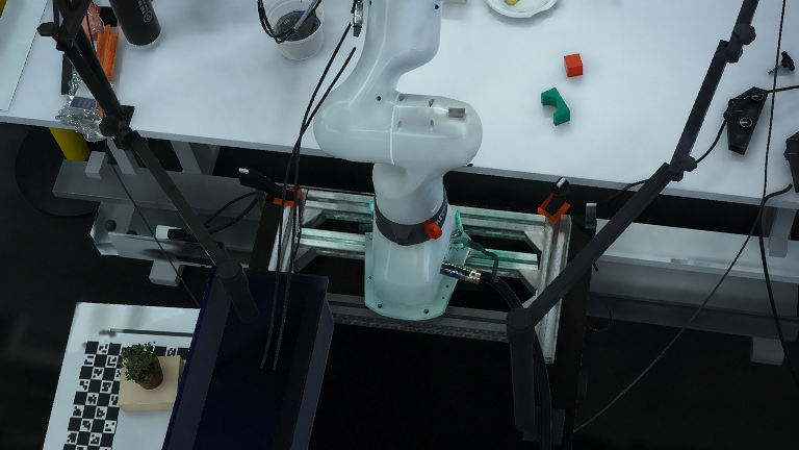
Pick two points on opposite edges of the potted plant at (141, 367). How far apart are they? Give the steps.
Real span ≈ 5.4 cm
Edges: (128, 370), (160, 363)
Span in the image = √((160 - 128)² + (370 - 363)²) = 33 px
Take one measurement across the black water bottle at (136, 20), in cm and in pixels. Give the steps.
Real span ≈ 7.2 cm
Edges: (120, 28), (154, 12)
Span in the image = √((154 - 120)² + (28 - 12)²) = 38 px
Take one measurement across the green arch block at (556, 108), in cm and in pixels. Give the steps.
Real span ≈ 6.7 cm
Edges: (546, 91), (564, 122)
Span in the image = √((564 - 546)² + (122 - 91)²) = 36 px
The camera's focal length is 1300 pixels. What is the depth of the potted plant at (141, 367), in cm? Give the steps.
Depth = focal length · real span / span in the image = 1300 · 5.4 / 33 = 212.7 cm
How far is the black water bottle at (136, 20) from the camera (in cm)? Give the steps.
Depth = focal length · real span / span in the image = 1300 · 7.2 / 38 = 246.3 cm
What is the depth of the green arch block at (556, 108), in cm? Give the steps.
Depth = focal length · real span / span in the image = 1300 · 6.7 / 36 = 241.9 cm
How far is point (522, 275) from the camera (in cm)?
221.0
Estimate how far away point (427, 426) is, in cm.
213.2
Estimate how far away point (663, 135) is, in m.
2.347
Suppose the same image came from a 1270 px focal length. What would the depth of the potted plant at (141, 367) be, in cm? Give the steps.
Depth = focal length · real span / span in the image = 1270 · 5.4 / 33 = 207.8 cm
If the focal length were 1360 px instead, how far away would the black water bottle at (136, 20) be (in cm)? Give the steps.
Depth = focal length · real span / span in the image = 1360 · 7.2 / 38 = 257.7 cm
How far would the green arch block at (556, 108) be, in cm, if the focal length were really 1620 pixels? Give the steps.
Depth = focal length · real span / span in the image = 1620 · 6.7 / 36 = 301.5 cm
